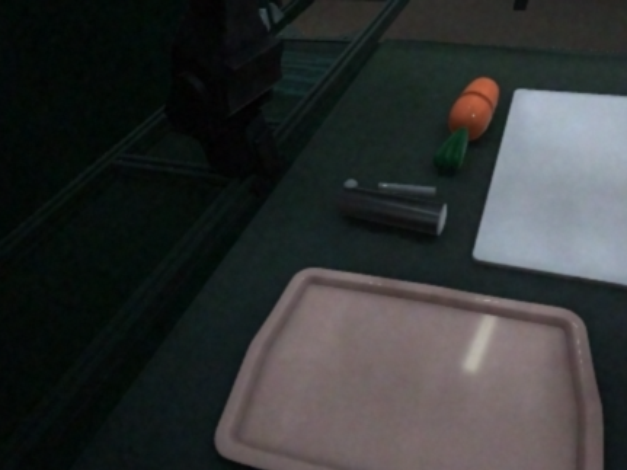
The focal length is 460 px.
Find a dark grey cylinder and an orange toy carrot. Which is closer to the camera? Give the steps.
Dark grey cylinder: at (360, 198), depth ≈ 40.3 cm
Orange toy carrot: at (474, 101), depth ≈ 47.1 cm
Comparison: 40.3 < 47.1
Answer: dark grey cylinder
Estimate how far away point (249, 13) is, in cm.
34.3
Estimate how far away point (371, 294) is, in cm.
35.7
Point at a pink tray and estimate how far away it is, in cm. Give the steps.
Position in the image: (514, 413)
Endpoints: (240, 366), (603, 429)
Size in pixels = sqrt((603 - 240)^2 + (429 - 366)^2) = 368 px
Real size ≈ 23.0 cm
Distance from the camera = focal length * real size / size in pixels = 460 * 23.0 / 368 = 28.8 cm
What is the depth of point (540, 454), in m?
0.265
